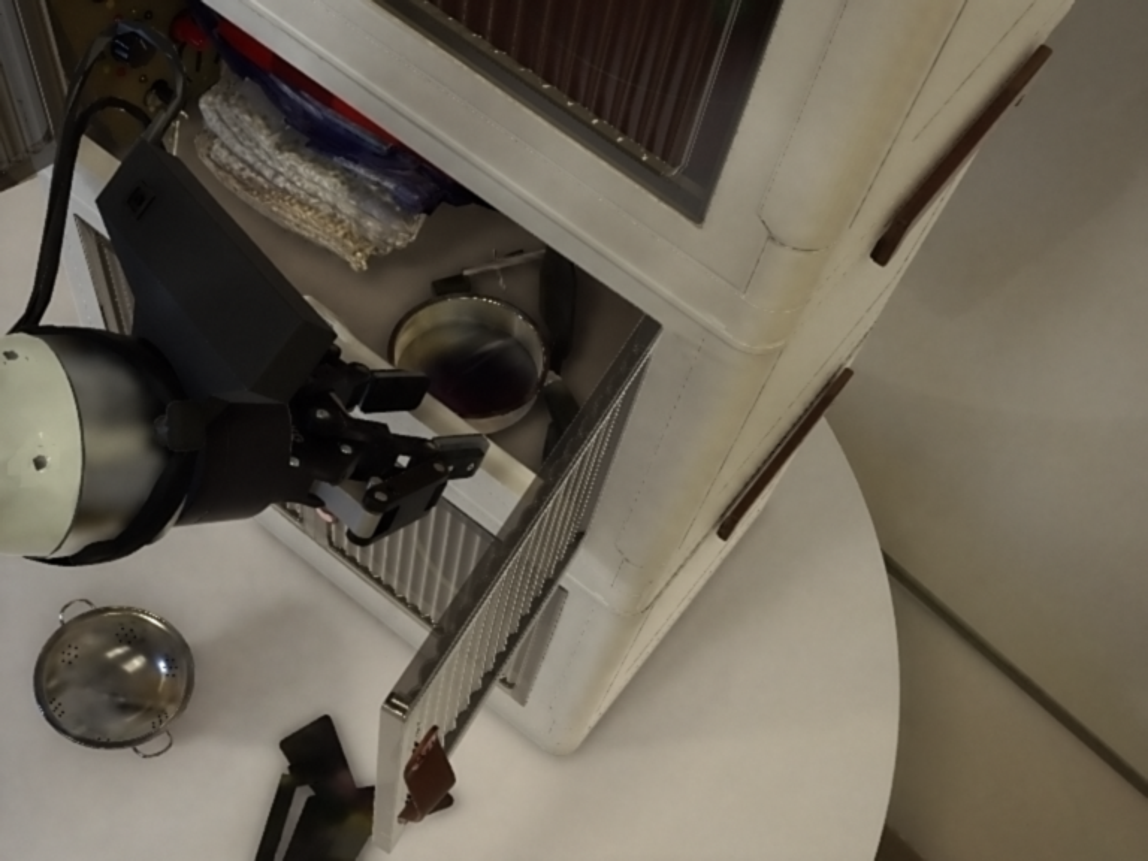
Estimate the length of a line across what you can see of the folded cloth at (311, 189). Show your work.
Actual size ≈ 13.9 cm
Endpoints: (198, 102), (390, 251)
Apparent size = √((390 − 198)² + (251 − 102)²) = 243 px
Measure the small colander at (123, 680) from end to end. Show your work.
Actual size ≈ 10.1 cm
Endpoints: (39, 653), (188, 702)
Apparent size = √((188 − 39)² + (702 − 653)²) = 157 px
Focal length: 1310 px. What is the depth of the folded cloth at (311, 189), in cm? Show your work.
Distance from the camera = focal length × actual size ÷ apparent size = 1310 × 13.9 ÷ 243 = 74.9 cm
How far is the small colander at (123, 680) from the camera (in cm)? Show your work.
Distance from the camera = focal length × actual size ÷ apparent size = 1310 × 10.1 ÷ 157 = 84.3 cm
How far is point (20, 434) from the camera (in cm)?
46.6
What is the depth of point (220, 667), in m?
0.94
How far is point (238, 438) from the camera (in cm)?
53.6
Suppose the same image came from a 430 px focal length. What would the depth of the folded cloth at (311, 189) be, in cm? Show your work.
Distance from the camera = focal length × actual size ÷ apparent size = 430 × 13.9 ÷ 243 = 24.6 cm
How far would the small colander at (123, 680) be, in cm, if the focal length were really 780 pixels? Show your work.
Distance from the camera = focal length × actual size ÷ apparent size = 780 × 10.1 ÷ 157 = 50.2 cm
